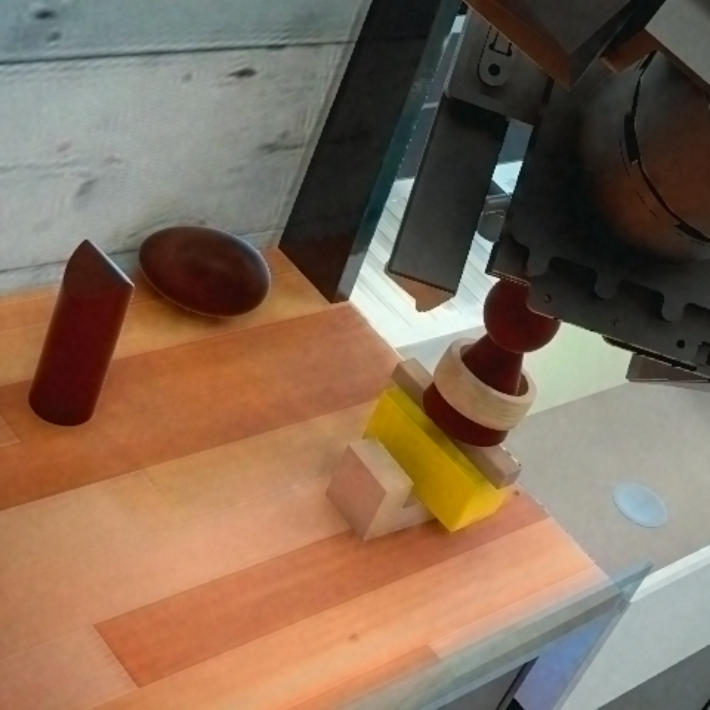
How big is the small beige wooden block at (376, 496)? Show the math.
Actual span ≈ 4.1 cm
Opposite edges: (343, 454), (401, 529)
Span in the image = √((401 − 343)² + (529 − 454)²) = 95 px
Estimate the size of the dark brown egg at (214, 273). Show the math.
Actual span ≈ 6.0 cm
Opposite edges: (139, 248), (269, 291)
Span in the image = √((269 − 139)² + (291 − 248)²) = 137 px
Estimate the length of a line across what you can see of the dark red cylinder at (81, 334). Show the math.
Actual span ≈ 2.6 cm
Opposite edges: (48, 324), (115, 346)
Span in the image = √((115 − 48)² + (346 − 324)²) = 71 px
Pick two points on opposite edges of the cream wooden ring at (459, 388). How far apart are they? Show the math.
Actual span ≈ 4.1 cm
Opposite edges: (441, 359), (527, 412)
Span in the image = √((527 − 441)² + (412 − 359)²) = 101 px
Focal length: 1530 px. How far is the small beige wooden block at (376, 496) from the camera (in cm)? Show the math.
Distance = focal length × actual span ÷ span in the image = 1530 × 4.1 ÷ 95 = 66.0 cm
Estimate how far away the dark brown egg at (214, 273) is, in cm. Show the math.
Distance = focal length × actual span ÷ span in the image = 1530 × 6.0 ÷ 137 = 67.0 cm
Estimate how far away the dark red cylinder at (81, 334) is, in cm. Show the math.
Distance = focal length × actual span ÷ span in the image = 1530 × 2.6 ÷ 71 = 56.0 cm
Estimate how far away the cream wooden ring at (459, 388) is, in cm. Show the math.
Distance = focal length × actual span ÷ span in the image = 1530 × 4.1 ÷ 101 = 62.1 cm
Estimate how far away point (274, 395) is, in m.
0.676
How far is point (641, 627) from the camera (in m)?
0.706
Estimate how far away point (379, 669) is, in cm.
57.8
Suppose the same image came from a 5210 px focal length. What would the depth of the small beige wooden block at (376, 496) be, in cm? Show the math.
Distance = focal length × actual span ÷ span in the image = 5210 × 4.1 ÷ 95 = 224.9 cm
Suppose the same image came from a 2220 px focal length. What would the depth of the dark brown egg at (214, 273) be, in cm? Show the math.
Distance = focal length × actual span ÷ span in the image = 2220 × 6.0 ÷ 137 = 97.2 cm
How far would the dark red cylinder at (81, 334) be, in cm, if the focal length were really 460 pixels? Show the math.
Distance = focal length × actual span ÷ span in the image = 460 × 2.6 ÷ 71 = 16.8 cm
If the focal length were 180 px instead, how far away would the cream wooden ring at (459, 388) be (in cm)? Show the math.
Distance = focal length × actual span ÷ span in the image = 180 × 4.1 ÷ 101 = 7.3 cm
